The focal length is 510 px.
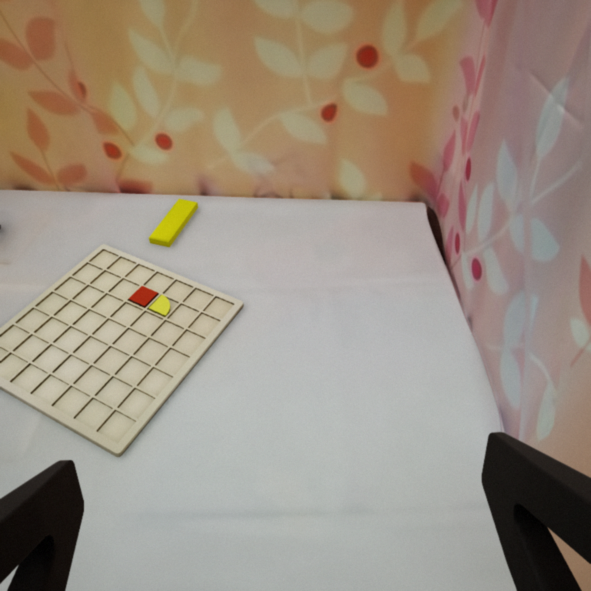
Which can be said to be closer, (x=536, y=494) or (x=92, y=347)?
(x=536, y=494)

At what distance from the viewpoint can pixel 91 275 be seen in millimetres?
641

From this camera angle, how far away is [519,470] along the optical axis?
9.6cm

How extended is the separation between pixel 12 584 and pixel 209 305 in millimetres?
516

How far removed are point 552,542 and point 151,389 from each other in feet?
1.56

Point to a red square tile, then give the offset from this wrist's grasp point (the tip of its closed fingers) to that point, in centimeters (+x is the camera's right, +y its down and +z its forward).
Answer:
(141, 300), offset (-18.0, -3.2, 49.4)

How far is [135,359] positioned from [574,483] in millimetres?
519

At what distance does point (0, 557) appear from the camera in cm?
8.1

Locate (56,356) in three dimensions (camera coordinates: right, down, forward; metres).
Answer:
(-0.260, 0.066, 0.554)

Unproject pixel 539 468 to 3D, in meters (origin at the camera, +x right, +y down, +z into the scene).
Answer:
(0.043, 0.030, 0.089)

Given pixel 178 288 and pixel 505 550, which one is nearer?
pixel 505 550

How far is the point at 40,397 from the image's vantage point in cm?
51.9

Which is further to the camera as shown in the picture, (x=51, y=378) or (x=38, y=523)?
(x=51, y=378)

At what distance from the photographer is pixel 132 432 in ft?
1.61

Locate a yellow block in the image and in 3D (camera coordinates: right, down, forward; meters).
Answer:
(165,228), at (-0.176, -0.090, 0.693)

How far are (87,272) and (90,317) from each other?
0.261 ft

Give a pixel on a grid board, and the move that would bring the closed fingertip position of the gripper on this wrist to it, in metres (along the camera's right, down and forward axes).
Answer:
[68, 330], offset (-0.255, 0.002, 0.468)

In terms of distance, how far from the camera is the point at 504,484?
10.3 centimetres

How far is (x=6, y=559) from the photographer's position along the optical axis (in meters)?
0.08

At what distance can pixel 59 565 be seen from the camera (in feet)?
0.33
